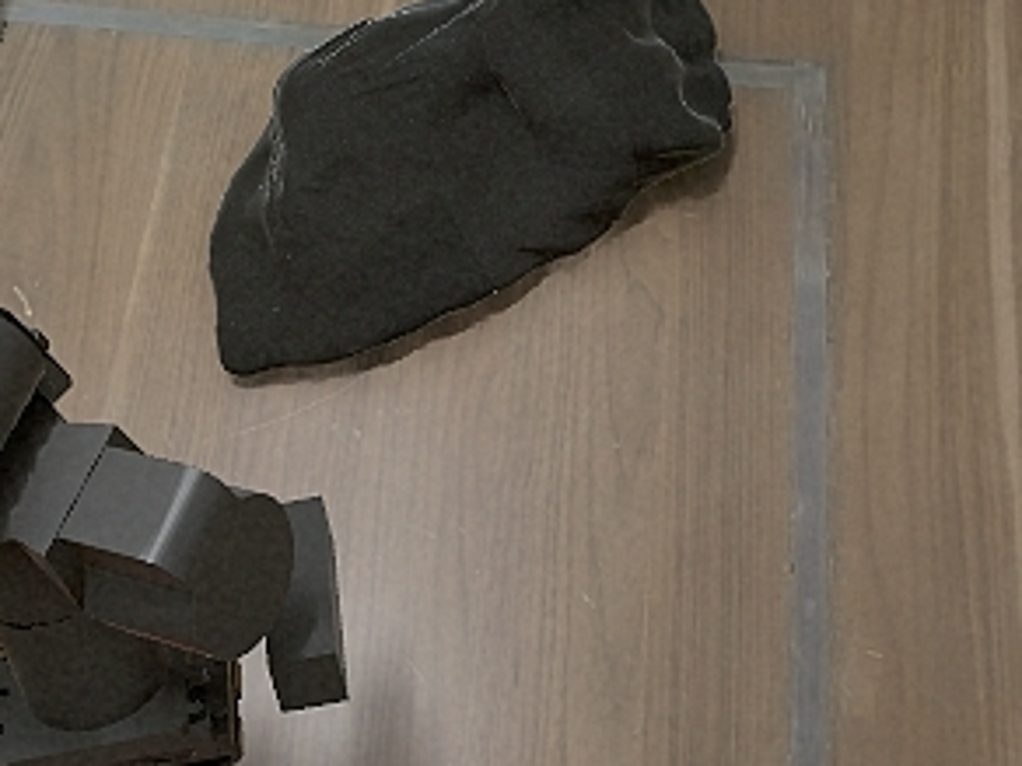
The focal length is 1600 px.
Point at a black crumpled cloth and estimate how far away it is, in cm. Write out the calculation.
Pixel: (481, 148)
Opposite edges: (210, 242), (716, 58)
Apparent span = sqrt((716 - 210)**2 + (242 - 58)**2) = 538 px
Physical span ~ 28.8 cm
Depth = focal length * physical span / apparent span = 1600 * 28.8 / 538 = 85.7 cm
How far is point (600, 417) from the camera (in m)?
0.801
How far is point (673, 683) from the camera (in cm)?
74.0
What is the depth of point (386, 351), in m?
0.822
